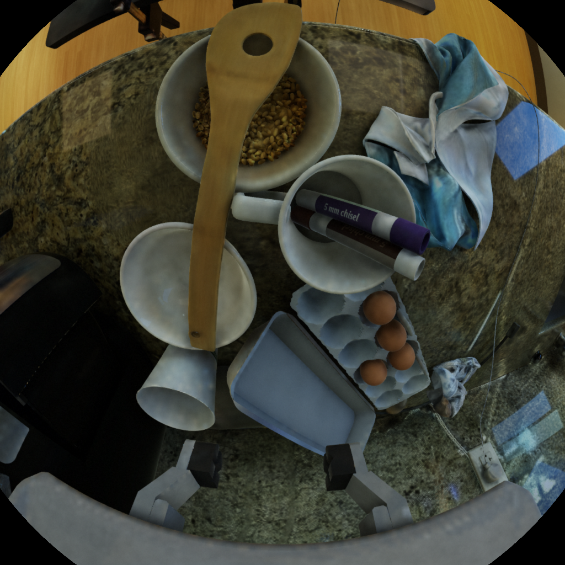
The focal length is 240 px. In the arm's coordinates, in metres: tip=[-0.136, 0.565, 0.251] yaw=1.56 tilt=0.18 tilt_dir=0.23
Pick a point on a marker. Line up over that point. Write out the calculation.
Marker: pixel (334, 232)
Where the gripper would land: (270, 270)
Gap right in the picture ≈ 0.050 m
Gap up in the picture ≈ 0.060 m
Picture right, in the arm's axes = (cos(yaw), sin(yaw)) = (cos(1.56), sin(1.56)) = (0.011, 1.000)
Picture up, in the arm's axes = (-sin(yaw), cos(yaw)) = (-1.000, 0.011)
Move = gap right × picture right + gap up × picture up = 0.050 × (0.011, 1.000) + 0.060 × (-1.000, 0.011) = (-0.059, 0.051) m
New position = tip + move = (-0.136, 0.565) + (-0.059, 0.051) = (-0.195, 0.616) m
Length of the move = √((-0.059)² + 0.051²) = 0.078 m
Already lined up (within 0.02 m)? 0.078 ≥ 0.02, so no
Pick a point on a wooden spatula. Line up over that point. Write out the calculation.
Wooden spatula: pixel (236, 83)
Where the gripper would land: (270, 270)
Gap right in the picture ≈ -0.020 m
Gap up in the picture ≈ 0.169 m
Picture right, in the arm's axes = (cos(yaw), sin(yaw)) = (cos(1.56), sin(1.56)) = (0.011, 1.000)
Picture up, in the arm's axes = (-sin(yaw), cos(yaw)) = (-1.000, 0.011)
Move = gap right × picture right + gap up × picture up = -0.020 × (0.011, 1.000) + 0.169 × (-1.000, 0.011) = (-0.169, -0.018) m
New position = tip + move = (-0.136, 0.565) + (-0.169, -0.018) = (-0.305, 0.547) m
Length of the move = √((-0.169)² + (-0.018)²) = 0.170 m
Already lined up (within 0.02 m)? 0.170 ≥ 0.02, so no
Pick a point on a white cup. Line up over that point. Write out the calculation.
White cup: pixel (184, 382)
Where the gripper would land: (270, 270)
Gap right in the picture ≈ -0.085 m
Gap up in the picture ≈ -0.069 m
Picture right, in the arm's axes = (cos(yaw), sin(yaw)) = (cos(1.56), sin(1.56)) = (0.011, 1.000)
Picture up, in the arm's axes = (-sin(yaw), cos(yaw)) = (-1.000, 0.011)
Move = gap right × picture right + gap up × picture up = -0.085 × (0.011, 1.000) + (-0.069) × (-1.000, 0.011) = (0.068, -0.086) m
New position = tip + move = (-0.136, 0.565) + (0.068, -0.086) = (-0.068, 0.479) m
Length of the move = √(0.068² + (-0.086)²) = 0.110 m
Already lined up (within 0.02 m)? 0.110 ≥ 0.02, so no
